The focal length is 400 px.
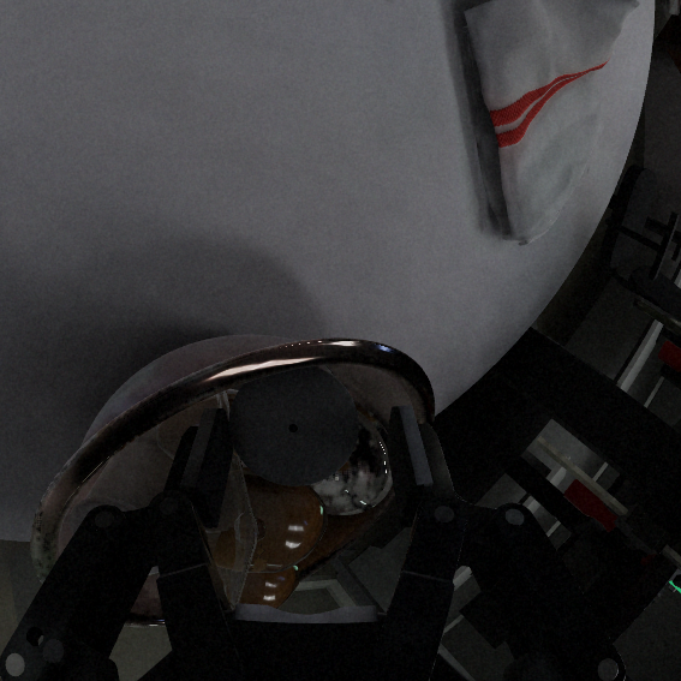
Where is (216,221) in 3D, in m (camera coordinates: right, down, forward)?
(-0.052, -0.050, 0.157)

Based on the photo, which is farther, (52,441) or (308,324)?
(308,324)

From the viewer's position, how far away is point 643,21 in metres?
0.26

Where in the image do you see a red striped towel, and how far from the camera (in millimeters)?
[512,40], 152 millimeters

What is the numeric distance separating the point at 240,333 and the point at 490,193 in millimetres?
189

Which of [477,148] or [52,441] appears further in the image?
[477,148]

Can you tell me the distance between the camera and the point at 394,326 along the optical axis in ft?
0.88

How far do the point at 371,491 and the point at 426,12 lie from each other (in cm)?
26.3

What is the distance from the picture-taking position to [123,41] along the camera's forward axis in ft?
0.31

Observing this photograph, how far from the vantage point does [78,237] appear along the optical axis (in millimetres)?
124

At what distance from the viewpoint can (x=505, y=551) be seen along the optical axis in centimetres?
8.2

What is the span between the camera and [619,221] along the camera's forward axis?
1227 mm

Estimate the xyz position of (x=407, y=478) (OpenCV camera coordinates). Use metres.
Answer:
(0.019, 0.038, 0.103)

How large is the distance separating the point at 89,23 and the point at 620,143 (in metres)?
0.52

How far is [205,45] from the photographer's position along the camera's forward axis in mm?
112

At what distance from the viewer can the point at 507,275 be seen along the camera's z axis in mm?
327

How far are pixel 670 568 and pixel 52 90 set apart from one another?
0.53 metres
